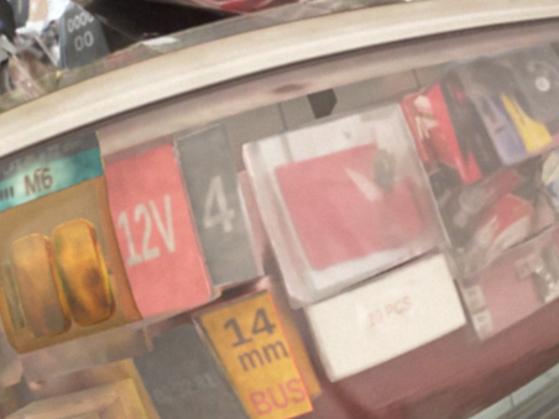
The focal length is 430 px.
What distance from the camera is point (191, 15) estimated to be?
581mm

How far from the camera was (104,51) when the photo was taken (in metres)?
0.664

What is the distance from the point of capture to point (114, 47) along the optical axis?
0.659 meters

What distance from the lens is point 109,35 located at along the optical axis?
2.183 ft

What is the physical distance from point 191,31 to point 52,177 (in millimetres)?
476

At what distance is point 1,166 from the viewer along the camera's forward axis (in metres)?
0.194

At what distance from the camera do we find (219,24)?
0.610m

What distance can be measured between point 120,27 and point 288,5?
0.280 meters

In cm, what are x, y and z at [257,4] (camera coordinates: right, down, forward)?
(-3.8, -32.1, 62.6)

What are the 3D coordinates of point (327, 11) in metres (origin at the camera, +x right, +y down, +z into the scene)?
(0.083, -0.362, 0.732)

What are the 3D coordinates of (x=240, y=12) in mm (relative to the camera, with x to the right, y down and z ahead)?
(-63, -301, 616)

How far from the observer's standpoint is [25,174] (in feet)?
0.638

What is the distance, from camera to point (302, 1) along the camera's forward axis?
0.686m

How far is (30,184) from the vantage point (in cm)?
19.4
